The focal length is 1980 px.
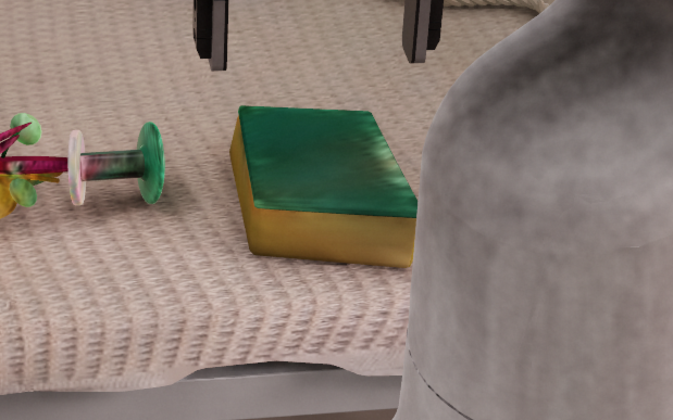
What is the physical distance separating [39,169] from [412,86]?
23.5 centimetres

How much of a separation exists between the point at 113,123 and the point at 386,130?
14.0cm

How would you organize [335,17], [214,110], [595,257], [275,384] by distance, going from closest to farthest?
[595,257], [275,384], [214,110], [335,17]

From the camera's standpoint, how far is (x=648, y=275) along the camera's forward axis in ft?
1.817

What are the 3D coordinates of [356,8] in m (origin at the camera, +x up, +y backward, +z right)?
(0.116, -1.135, 0.011)

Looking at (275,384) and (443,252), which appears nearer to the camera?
(443,252)

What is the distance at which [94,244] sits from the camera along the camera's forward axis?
920 millimetres

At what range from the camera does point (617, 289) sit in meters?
0.556

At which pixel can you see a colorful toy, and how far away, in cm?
[26, 172], 91.4 cm

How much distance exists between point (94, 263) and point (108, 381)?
0.076m

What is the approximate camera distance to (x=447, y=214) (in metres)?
0.577

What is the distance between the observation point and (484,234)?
0.565m

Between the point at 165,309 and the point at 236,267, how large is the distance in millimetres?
46

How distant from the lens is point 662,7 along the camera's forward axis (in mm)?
566

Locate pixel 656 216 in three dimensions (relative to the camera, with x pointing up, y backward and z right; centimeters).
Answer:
(-0.2, -54.5, 8.8)

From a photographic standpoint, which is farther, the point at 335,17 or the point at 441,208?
the point at 335,17

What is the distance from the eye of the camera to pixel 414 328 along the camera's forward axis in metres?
0.617

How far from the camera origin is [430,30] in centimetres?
90.8
